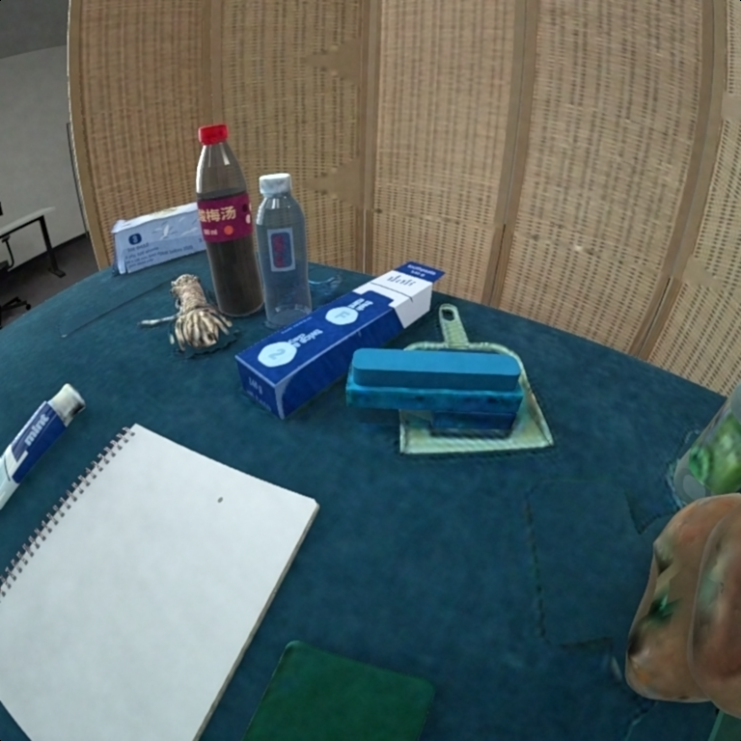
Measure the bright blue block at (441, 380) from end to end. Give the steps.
Physical size ~ 13.1 cm
Edges: (348, 377), (519, 384)
Size in the image = sqrt((519 - 348)**2 + (384 - 377)**2) = 171 px
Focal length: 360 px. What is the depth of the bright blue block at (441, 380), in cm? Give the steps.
Distance = focal length * physical size / size in the image = 360 * 13.1 / 171 = 27.6 cm
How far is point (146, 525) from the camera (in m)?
0.20
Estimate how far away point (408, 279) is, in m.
0.43
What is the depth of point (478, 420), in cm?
27.7
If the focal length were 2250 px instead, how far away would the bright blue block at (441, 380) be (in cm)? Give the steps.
Distance = focal length * physical size / size in the image = 2250 * 13.1 / 171 = 172.4 cm
